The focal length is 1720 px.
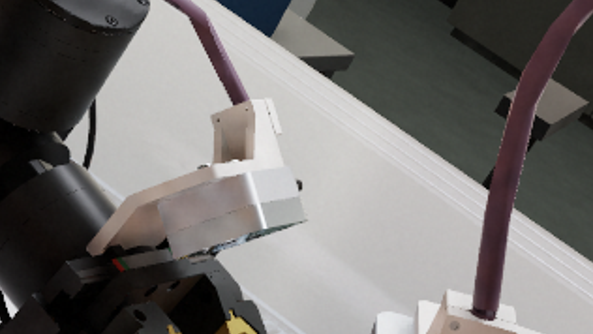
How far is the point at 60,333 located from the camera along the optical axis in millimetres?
641

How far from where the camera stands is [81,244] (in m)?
0.669

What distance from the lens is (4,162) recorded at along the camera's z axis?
26.83 inches

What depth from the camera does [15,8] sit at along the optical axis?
0.645m

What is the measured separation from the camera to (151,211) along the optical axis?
657 millimetres

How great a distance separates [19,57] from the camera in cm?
65.2
